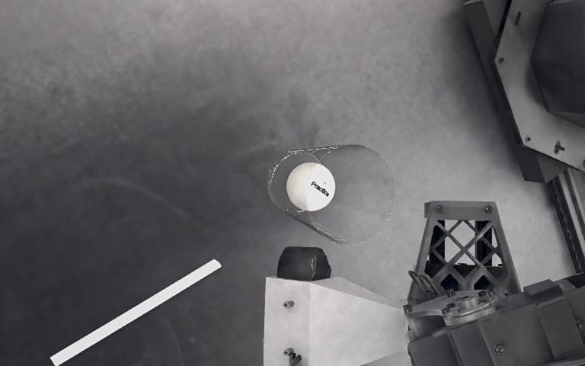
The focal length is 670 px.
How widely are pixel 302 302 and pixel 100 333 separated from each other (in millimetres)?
213

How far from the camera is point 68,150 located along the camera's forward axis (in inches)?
19.44

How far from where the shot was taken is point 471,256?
1.333 feet

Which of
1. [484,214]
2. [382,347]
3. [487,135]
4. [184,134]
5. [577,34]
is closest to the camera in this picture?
[382,347]

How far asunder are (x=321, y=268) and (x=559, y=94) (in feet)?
1.09

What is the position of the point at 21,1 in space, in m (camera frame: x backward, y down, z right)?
(-0.471, -0.127, -0.189)

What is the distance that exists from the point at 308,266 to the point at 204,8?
246 millimetres

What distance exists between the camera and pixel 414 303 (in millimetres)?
396

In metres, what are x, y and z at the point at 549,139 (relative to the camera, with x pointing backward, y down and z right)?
(-0.628, -0.041, 0.240)

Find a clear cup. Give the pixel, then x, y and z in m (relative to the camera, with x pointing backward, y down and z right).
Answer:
[344,220], at (-0.536, 0.030, 0.042)

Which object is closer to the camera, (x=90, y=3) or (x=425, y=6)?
(x=90, y=3)

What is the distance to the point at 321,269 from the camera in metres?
0.38

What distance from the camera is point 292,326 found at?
38.0cm

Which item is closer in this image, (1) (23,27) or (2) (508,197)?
(1) (23,27)

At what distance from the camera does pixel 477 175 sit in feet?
2.15

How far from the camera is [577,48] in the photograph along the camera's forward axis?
56.5 cm

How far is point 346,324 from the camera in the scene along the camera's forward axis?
14.82 inches

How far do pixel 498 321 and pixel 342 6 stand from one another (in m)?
0.36
